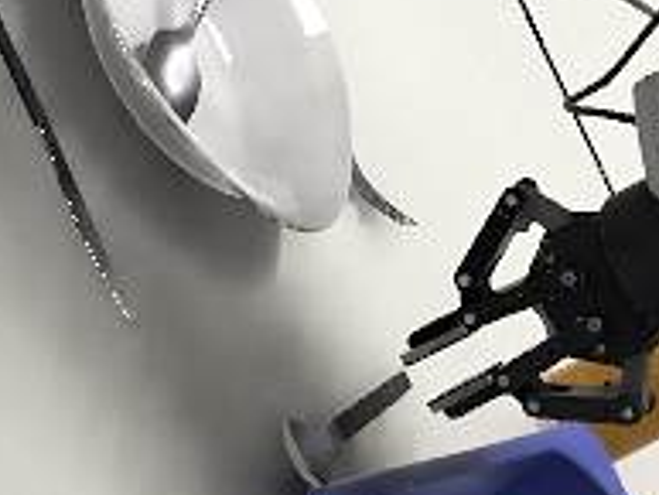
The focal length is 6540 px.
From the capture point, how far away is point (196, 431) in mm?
3064

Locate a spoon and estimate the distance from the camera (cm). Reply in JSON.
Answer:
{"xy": [349, 425], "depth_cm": 318.7}

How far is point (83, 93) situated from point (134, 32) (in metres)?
0.080

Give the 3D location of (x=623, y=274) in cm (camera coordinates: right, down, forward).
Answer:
(13.9, 1.3, 309.0)

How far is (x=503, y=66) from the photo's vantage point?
140.68 inches

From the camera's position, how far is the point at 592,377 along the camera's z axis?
3.397 metres

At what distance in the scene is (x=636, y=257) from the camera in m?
3.086

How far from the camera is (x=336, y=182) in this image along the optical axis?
10.590ft

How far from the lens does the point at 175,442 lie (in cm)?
304.2

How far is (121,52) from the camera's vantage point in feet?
10.154

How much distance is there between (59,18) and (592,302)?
0.290 metres

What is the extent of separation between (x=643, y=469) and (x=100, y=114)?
48.1 cm

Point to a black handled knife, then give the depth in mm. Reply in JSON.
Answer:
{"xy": [83, 230], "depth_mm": 3057}

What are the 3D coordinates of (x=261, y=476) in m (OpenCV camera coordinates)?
(-0.032, 0.108, 3.100)

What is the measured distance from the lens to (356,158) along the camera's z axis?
11.012ft

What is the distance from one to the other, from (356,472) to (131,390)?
0.644 feet
